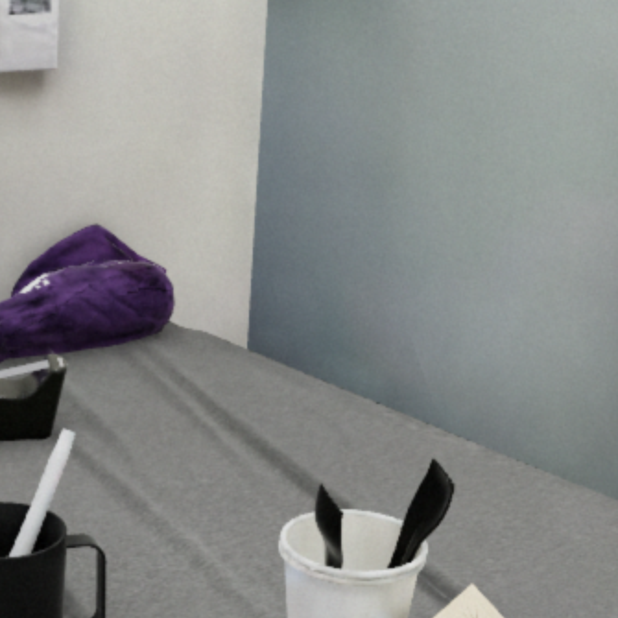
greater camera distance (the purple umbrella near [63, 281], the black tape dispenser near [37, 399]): the purple umbrella
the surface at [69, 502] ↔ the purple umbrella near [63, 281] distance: 39 cm
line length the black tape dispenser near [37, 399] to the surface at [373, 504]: 30 cm
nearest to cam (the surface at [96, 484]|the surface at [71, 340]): the surface at [96, 484]
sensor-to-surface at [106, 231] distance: 172 cm
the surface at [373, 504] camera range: 131 cm
